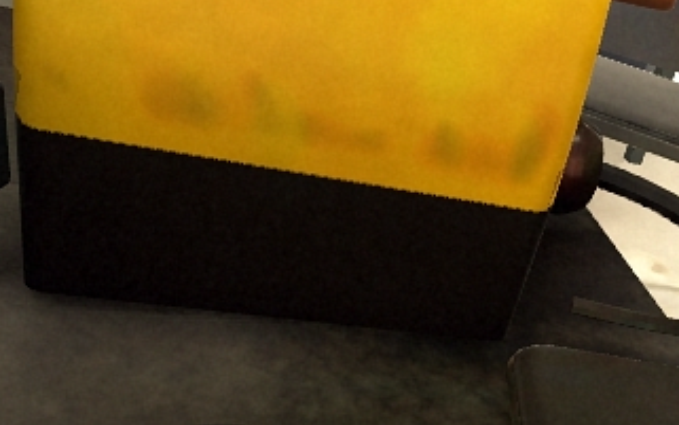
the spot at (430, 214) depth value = 106 mm
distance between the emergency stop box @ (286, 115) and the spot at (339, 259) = 22 mm
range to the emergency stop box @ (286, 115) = 100 mm
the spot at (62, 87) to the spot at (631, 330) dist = 96 mm
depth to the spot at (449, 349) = 115 mm
